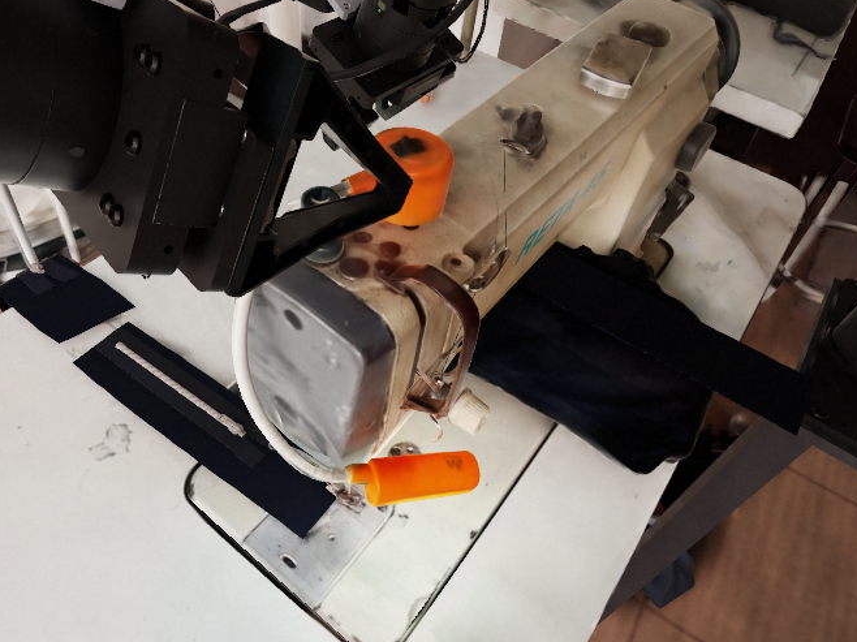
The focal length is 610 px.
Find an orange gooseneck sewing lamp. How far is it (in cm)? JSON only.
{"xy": [413, 481], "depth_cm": 32.1}
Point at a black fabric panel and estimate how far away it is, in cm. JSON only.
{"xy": [559, 268], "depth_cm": 49.1}
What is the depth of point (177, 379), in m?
0.481
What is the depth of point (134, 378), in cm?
47.8
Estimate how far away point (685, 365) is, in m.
0.437
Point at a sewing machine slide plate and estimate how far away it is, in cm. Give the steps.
Position in the image: (349, 535)
Edges: (284, 563), (334, 504)
Span in pixels = sqrt((334 - 284)**2 + (563 - 504)**2) = 77 px
True span ~ 5.0 cm
Depth = focal length * true span / span in pixels = 610 * 5.0 / 77 = 39.6 cm
